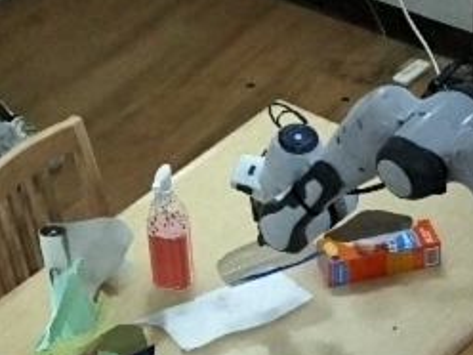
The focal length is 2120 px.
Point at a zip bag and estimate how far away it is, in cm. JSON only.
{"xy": [241, 270], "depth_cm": 384.3}
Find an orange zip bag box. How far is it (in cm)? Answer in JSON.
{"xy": [340, 262], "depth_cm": 388.5}
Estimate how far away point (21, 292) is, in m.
3.99
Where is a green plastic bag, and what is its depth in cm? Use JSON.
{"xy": [79, 321], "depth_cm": 361.9}
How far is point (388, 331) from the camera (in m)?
3.81
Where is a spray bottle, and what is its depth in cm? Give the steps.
Location: (163, 250)
Endpoints: (148, 245), (192, 241)
Apparent span = sqrt((192 - 148)^2 + (245 - 241)^2) = 44 px
Actual span ≈ 8.1 cm
Distance from the camera = focal length * actual span / apparent span = 2120 * 8.1 / 44 = 390.3 cm
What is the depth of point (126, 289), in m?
3.97
